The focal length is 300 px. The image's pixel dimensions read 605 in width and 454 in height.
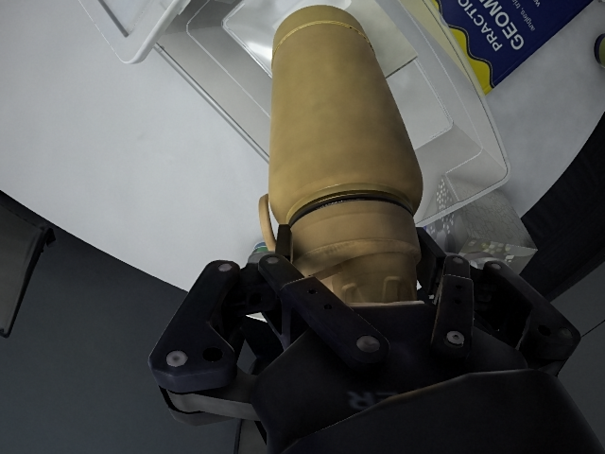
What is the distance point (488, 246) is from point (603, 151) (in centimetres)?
145.5

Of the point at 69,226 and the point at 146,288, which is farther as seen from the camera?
the point at 146,288

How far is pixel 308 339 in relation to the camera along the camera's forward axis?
0.269 ft

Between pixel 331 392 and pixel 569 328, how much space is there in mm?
88

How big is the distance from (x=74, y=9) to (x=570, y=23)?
2.189ft

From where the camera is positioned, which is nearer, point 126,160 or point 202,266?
point 126,160

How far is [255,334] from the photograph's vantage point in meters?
1.100

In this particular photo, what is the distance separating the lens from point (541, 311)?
0.084 metres

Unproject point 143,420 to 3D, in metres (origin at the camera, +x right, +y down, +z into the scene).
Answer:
(-0.761, 0.923, 1.097)

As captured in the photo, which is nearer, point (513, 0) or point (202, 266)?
point (513, 0)

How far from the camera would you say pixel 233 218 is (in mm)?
485

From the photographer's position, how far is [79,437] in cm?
86.7

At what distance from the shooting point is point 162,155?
1.366ft

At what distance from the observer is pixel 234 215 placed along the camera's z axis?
0.479 meters

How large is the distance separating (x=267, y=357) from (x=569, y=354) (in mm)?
1291

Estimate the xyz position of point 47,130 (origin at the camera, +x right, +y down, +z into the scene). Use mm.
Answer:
(-465, -175, 394)

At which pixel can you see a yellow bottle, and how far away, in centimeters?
(340, 111), 14.6 centimeters

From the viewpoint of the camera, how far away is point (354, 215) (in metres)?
0.128
